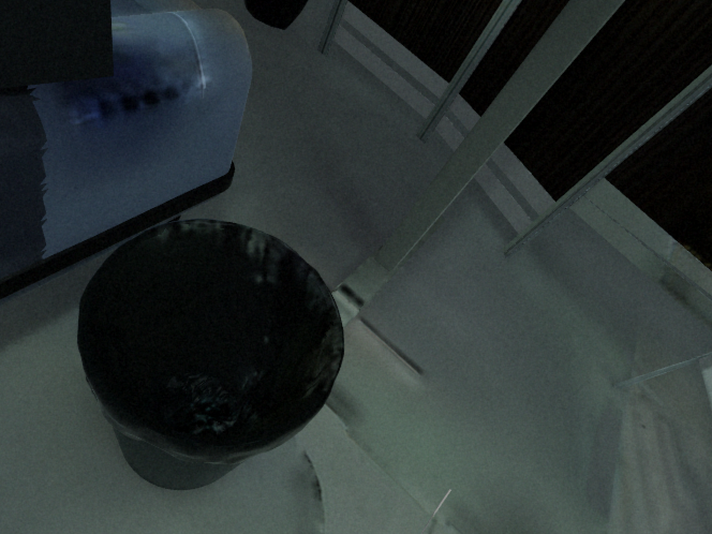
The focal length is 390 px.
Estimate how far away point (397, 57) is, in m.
1.293
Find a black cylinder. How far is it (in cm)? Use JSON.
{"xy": [196, 403], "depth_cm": 57.5}
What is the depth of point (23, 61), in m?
0.296
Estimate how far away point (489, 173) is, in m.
1.166
